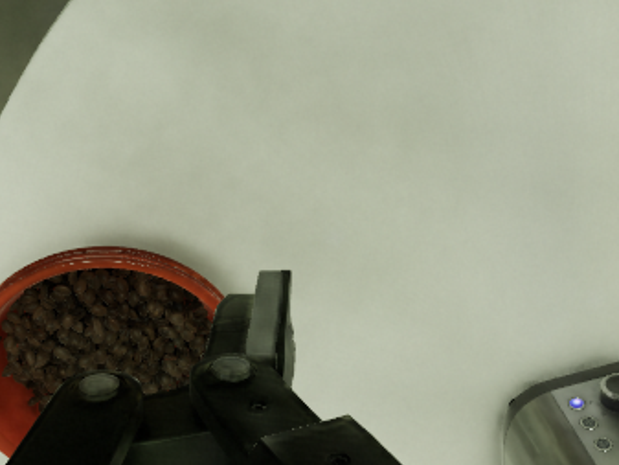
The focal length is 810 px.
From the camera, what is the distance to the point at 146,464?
0.363ft

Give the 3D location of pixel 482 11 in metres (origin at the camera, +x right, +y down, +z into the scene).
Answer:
(0.098, -0.125, 0.475)

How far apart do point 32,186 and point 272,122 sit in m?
0.147

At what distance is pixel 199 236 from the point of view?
50.9 cm

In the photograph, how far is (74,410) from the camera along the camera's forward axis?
106 millimetres

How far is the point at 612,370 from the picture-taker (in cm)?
58.7

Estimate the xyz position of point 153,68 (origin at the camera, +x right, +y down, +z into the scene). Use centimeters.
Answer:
(-8.8, -9.2, 45.8)

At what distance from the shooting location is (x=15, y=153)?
467 millimetres

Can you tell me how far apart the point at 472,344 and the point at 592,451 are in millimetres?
105

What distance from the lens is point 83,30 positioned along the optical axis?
17.42 inches

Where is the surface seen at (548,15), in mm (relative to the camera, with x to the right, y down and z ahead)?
(138, -125, 482)

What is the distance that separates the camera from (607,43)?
49.6cm

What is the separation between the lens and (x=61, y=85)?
0.454m

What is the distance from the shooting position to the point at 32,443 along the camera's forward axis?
0.324 feet

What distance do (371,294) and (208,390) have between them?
44.1 centimetres
